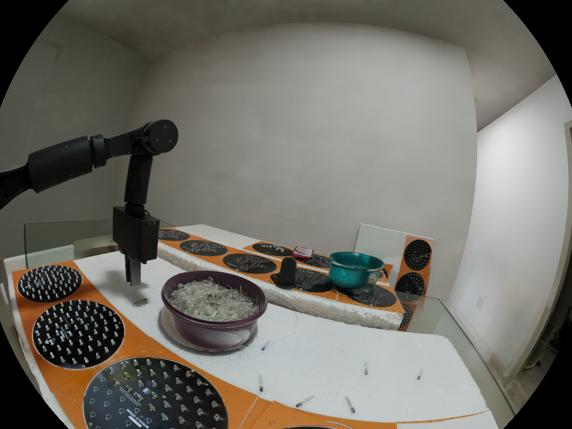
measured depth of the led panel at (199, 246): 29.4 inches
distance camera to the purple bowl at (230, 330): 11.0 inches
more distant of the teal bowl at (351, 270) / the black board at (91, 337): The teal bowl
depth to pixel (314, 4): 40.1 inches
pixel (400, 394) z-depth: 8.4 inches
estimated depth of pixel (112, 284): 14.2 inches
